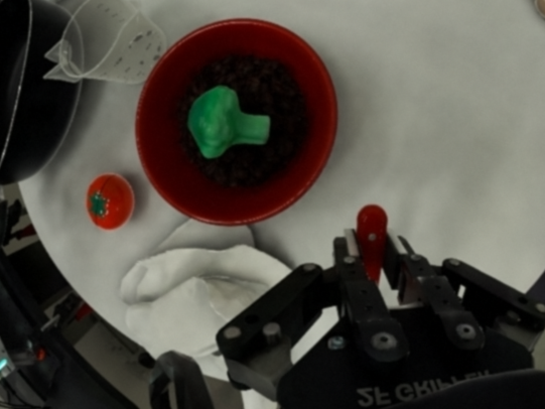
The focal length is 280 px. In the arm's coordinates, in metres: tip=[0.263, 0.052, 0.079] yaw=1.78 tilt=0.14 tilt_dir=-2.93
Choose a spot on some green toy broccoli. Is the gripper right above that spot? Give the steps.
Green toy broccoli: at (210, 117)
Where the gripper would land: (349, 211)
Gap right in the picture ≈ -0.100 m
Gap up in the picture ≈ 0.083 m
Picture right, in the arm's axes = (cos(yaw), sin(yaw)) = (cos(1.78), sin(1.78)) = (-0.208, 0.978)
Picture up, in the arm's axes = (-sin(yaw), cos(yaw)) = (-0.978, -0.208)
Move = gap right * picture right + gap up * picture up = -0.100 * (-0.208, 0.978) + 0.083 * (-0.978, -0.208) = (-0.060, -0.115) m
Goal = tip + move = (0.263, 0.052) + (-0.060, -0.115) = (0.203, -0.063) m
Distance to move = sqrt((-0.060)^2 + (-0.115)^2) = 0.130 m
Lined up (within 0.02 m)? 0.130 >= 0.02, so no
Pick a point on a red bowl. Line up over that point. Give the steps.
Red bowl: at (155, 114)
Where the gripper would land: (349, 211)
Gap right in the picture ≈ -0.165 m
Gap up in the picture ≈ 0.098 m
Picture right, in the arm's axes = (cos(yaw), sin(yaw)) = (cos(1.78), sin(1.78)) = (-0.208, 0.978)
Picture up, in the arm's axes = (-sin(yaw), cos(yaw)) = (-0.978, -0.208)
Move = gap right * picture right + gap up * picture up = -0.165 * (-0.208, 0.978) + 0.098 * (-0.978, -0.208) = (-0.062, -0.182) m
Goal = tip + move = (0.263, 0.052) + (-0.062, -0.182) = (0.201, -0.130) m
Distance to move = sqrt((-0.062)^2 + (-0.182)^2) = 0.192 m
Lined up to begin with (within 0.02 m)? 0.192 >= 0.02, so no
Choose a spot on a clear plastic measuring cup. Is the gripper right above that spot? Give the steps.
Clear plastic measuring cup: at (95, 35)
Where the gripper would land: (349, 211)
Gap right in the picture ≈ -0.243 m
Gap up in the picture ≈ 0.197 m
Picture right, in the arm's axes = (cos(yaw), sin(yaw)) = (cos(1.78), sin(1.78)) = (-0.208, 0.978)
Picture up, in the arm's axes = (-sin(yaw), cos(yaw)) = (-0.978, -0.208)
Move = gap right * picture right + gap up * picture up = -0.243 * (-0.208, 0.978) + 0.197 * (-0.978, -0.208) = (-0.142, -0.279) m
Goal = tip + move = (0.263, 0.052) + (-0.142, -0.279) = (0.121, -0.227) m
Distance to move = sqrt((-0.142)^2 + (-0.279)^2) = 0.313 m
Lined up (within 0.02 m)? 0.313 >= 0.02, so no
